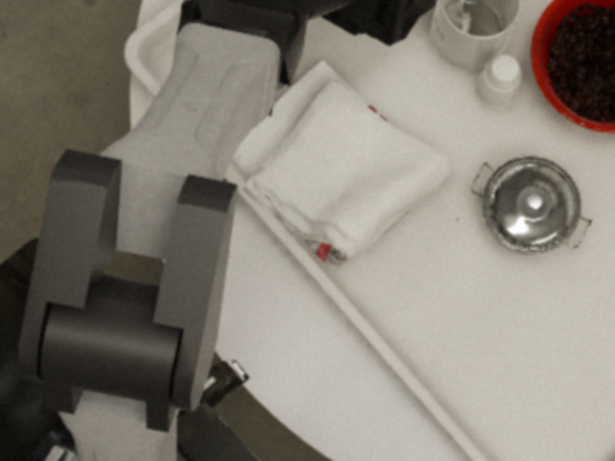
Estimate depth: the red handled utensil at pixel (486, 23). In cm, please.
121.5
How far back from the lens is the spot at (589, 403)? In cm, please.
116.3
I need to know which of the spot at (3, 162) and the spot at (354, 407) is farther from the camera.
spot at (3, 162)
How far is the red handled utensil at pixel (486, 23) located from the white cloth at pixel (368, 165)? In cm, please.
19.6
